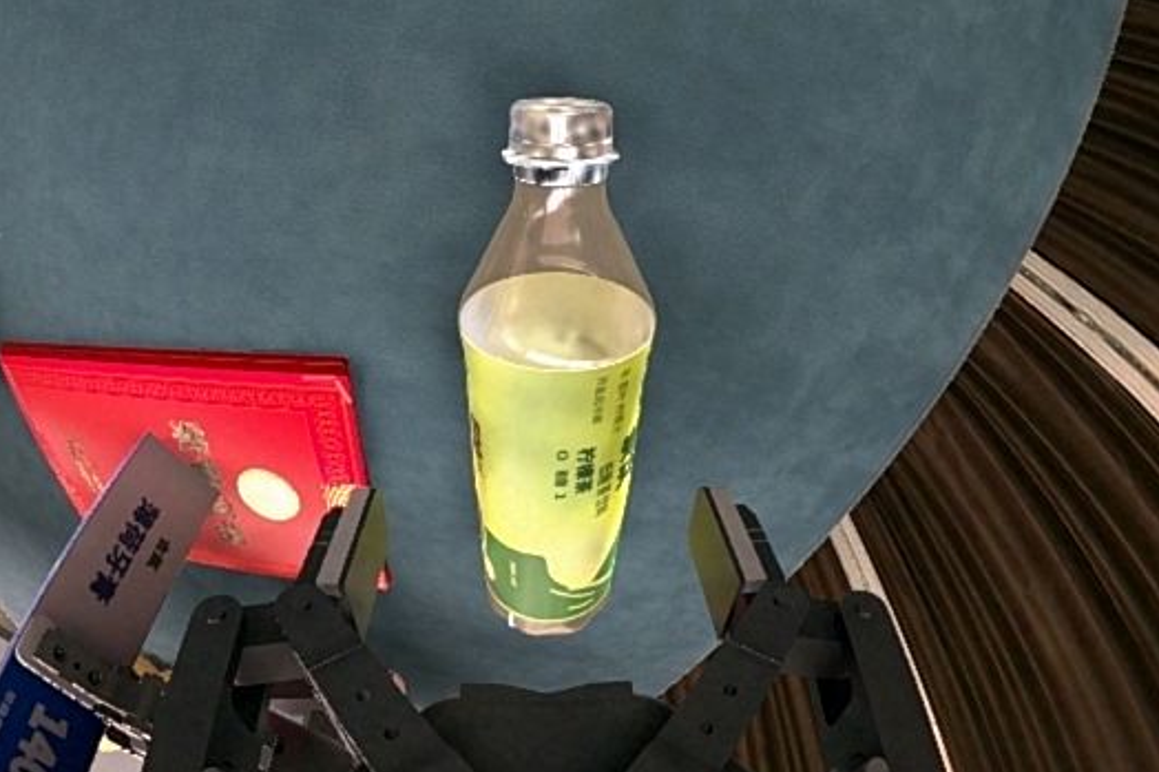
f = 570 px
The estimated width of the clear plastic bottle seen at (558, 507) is 5 cm.
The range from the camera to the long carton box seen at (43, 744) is 12 cm.
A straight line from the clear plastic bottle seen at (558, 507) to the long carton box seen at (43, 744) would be 22 cm long.
